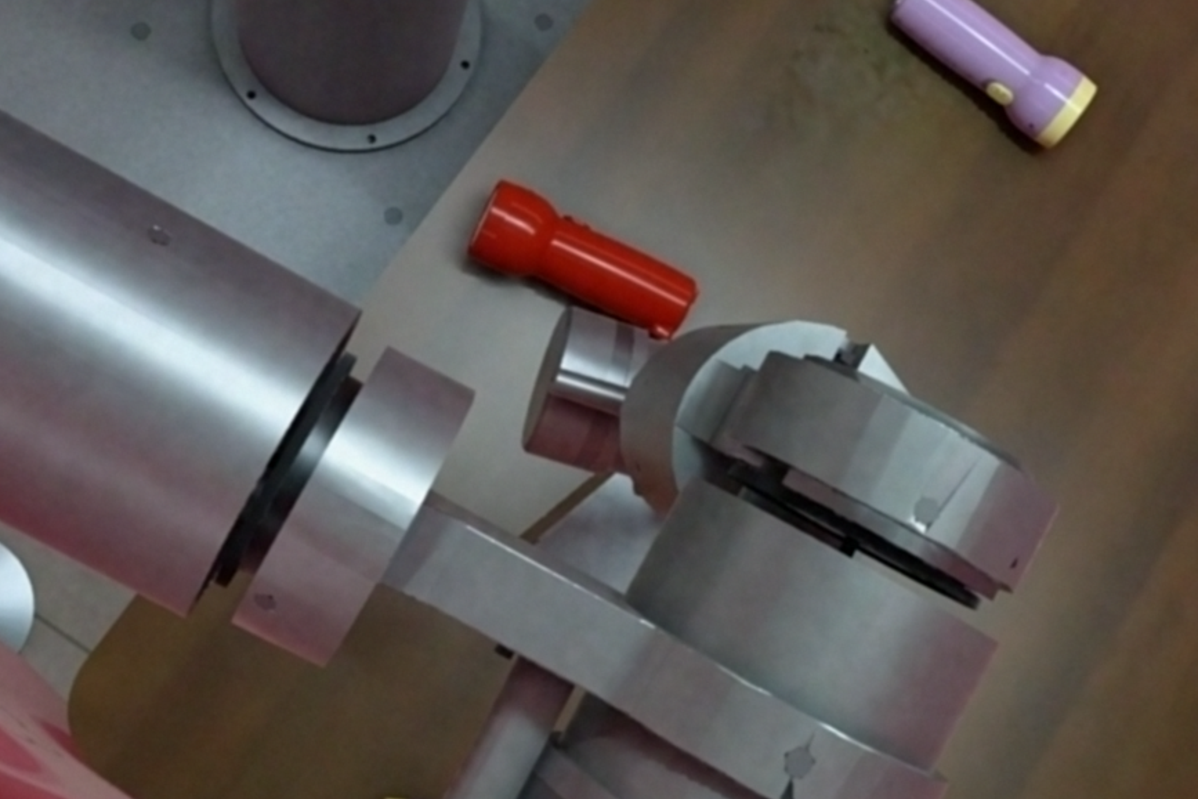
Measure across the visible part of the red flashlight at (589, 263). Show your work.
Actual size ≈ 11.9 cm
Opposite edges: (482, 215), (689, 309)
Size in the image = √((689 - 482)² + (309 - 215)²) = 227 px
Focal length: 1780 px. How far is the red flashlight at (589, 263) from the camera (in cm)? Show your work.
Distance = focal length · actual size / size in the image = 1780 · 11.9 / 227 = 93.3 cm
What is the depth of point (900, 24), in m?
1.00
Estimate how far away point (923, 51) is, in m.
1.02
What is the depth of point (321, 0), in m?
1.03
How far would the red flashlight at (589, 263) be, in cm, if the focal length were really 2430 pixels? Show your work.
Distance = focal length · actual size / size in the image = 2430 · 11.9 / 227 = 127.4 cm
